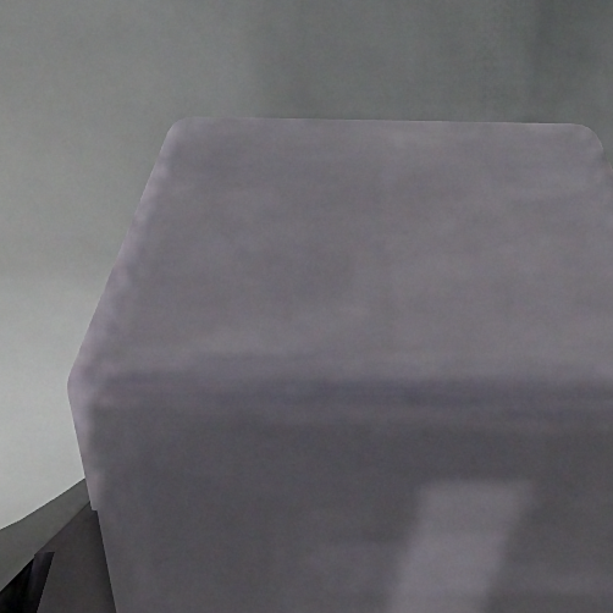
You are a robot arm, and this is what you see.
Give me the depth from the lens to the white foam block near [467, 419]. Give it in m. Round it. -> About 0.10 metres.
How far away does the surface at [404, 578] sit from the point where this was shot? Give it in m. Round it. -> About 0.11 metres.
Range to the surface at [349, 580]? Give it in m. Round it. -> About 0.11 metres.
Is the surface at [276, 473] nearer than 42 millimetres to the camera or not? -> No.
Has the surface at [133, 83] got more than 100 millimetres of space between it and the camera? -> Yes.
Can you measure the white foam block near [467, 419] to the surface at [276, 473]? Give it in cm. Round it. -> About 2 centimetres.
